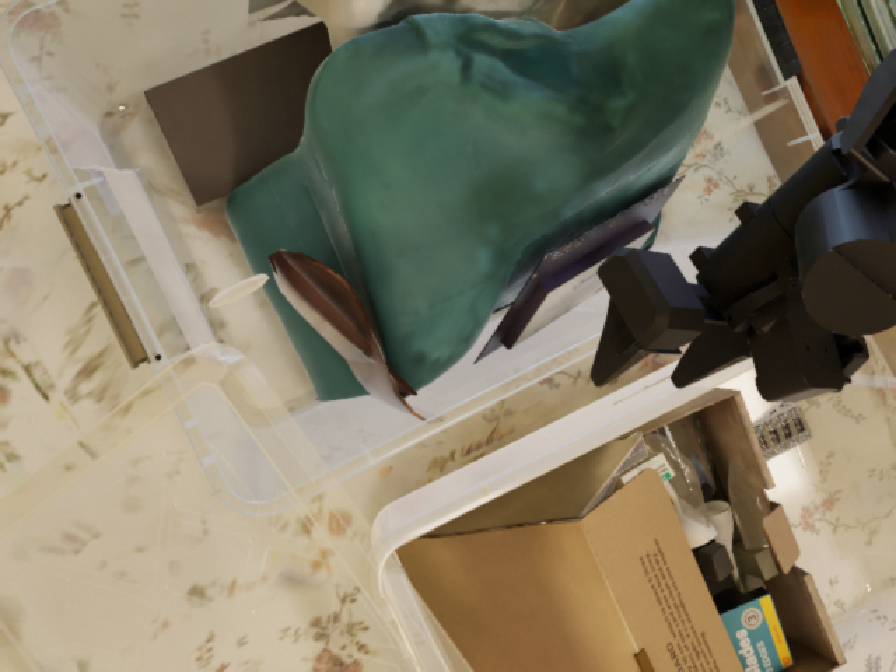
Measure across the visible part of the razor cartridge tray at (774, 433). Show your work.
Actual span ~ 4.2 cm
Edges: (773, 413), (791, 449)
Span in pixels = sqrt((791 - 773)**2 + (449 - 413)**2) = 40 px
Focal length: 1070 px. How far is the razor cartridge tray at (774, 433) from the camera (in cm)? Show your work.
Depth = focal length * actual span / span in pixels = 1070 * 4.2 / 40 = 112.3 cm
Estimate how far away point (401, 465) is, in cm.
101.8
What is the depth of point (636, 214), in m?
0.904
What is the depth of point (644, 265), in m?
0.618
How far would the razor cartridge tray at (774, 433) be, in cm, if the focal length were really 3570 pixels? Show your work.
Depth = focal length * actual span / span in pixels = 3570 * 4.2 / 40 = 374.9 cm
